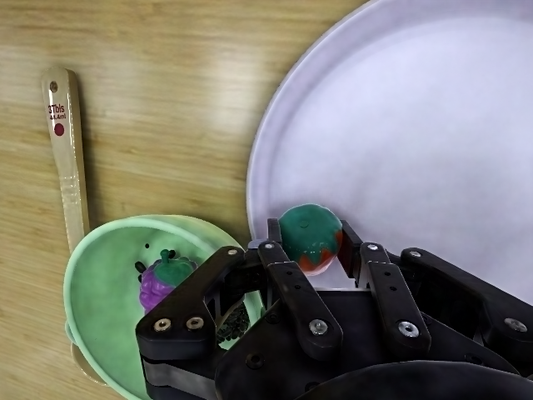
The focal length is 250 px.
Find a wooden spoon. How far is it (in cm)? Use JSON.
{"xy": [72, 167], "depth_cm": 21.2}
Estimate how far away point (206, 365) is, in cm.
7.4
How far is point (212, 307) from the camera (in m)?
0.102
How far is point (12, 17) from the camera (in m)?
0.214
